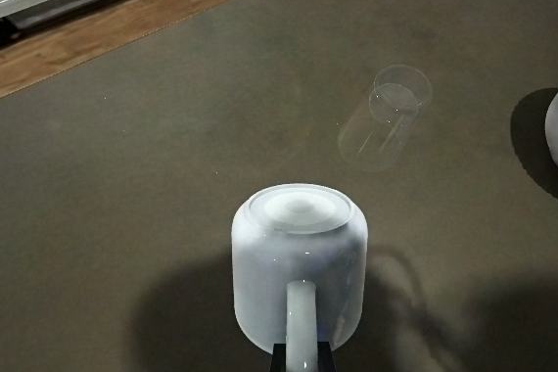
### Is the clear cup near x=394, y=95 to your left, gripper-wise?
nope

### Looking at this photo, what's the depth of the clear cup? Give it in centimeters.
Relative to the camera, the clear cup sits at a depth of 17.7 cm.

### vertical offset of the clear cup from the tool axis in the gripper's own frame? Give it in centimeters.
To bring the jaws onto the clear cup vertically in the wrist view, the gripper should travel 17.5 cm up.

